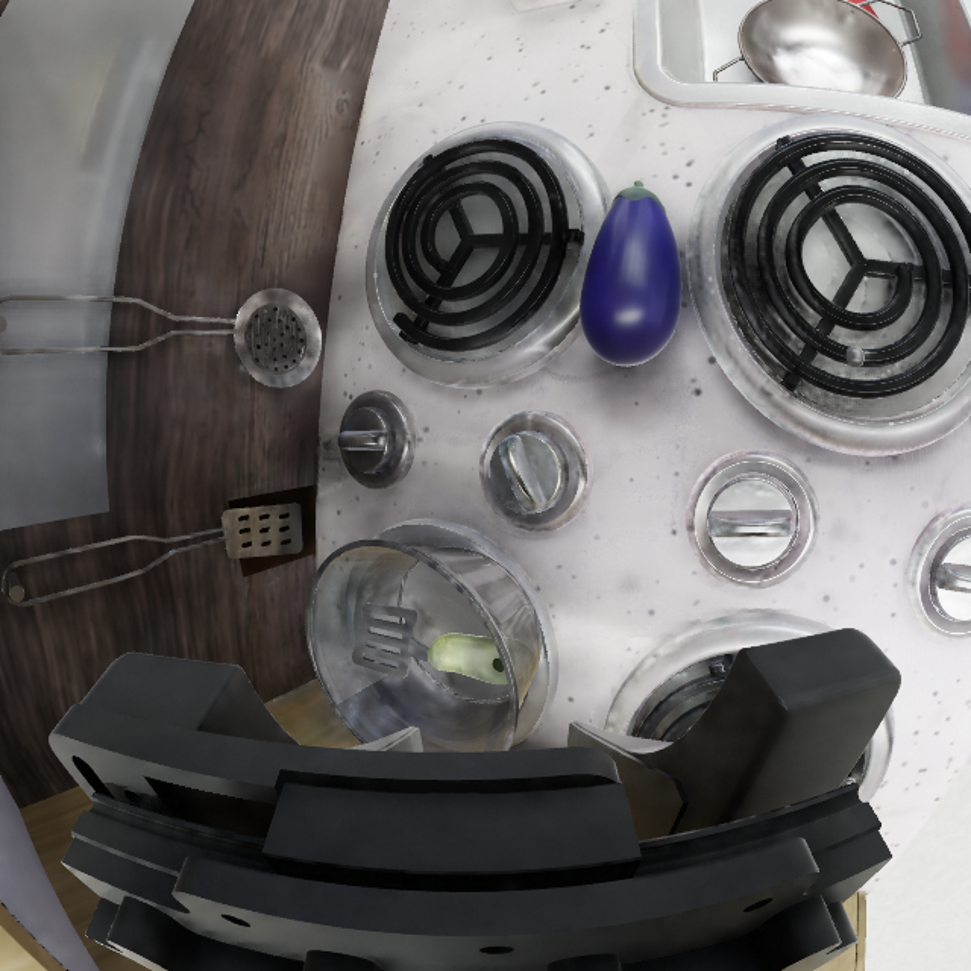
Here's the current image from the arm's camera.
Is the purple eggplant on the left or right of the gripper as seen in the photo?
right

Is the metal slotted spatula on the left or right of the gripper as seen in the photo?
left

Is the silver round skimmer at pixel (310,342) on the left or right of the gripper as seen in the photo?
left

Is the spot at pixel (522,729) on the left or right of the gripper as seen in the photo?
right

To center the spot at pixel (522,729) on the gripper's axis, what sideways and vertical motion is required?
1.6 cm right, then 6.5 cm down

